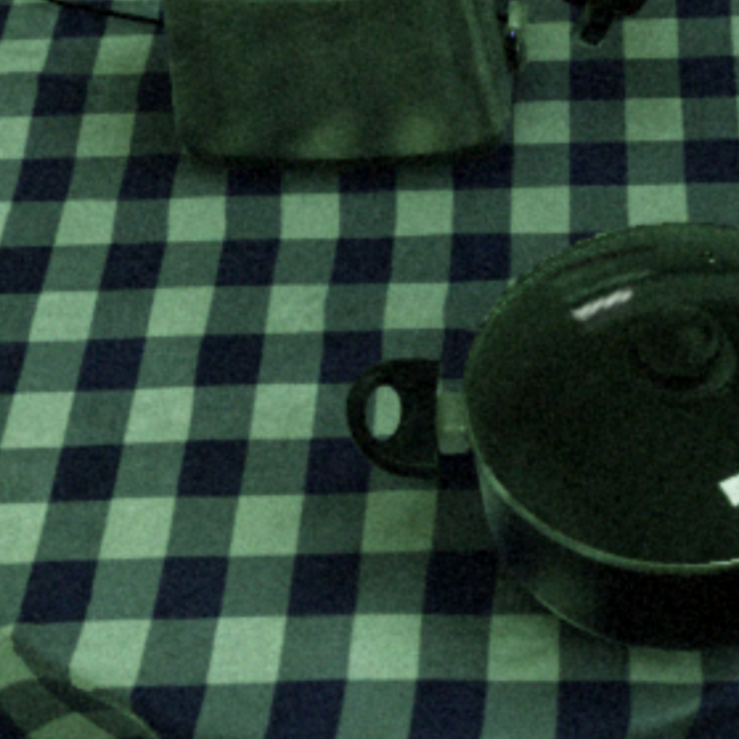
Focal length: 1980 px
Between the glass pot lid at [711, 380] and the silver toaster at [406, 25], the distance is 35 cm.
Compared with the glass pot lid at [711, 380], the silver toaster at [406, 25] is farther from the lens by 21 cm.
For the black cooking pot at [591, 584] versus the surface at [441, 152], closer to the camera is the black cooking pot at [591, 584].
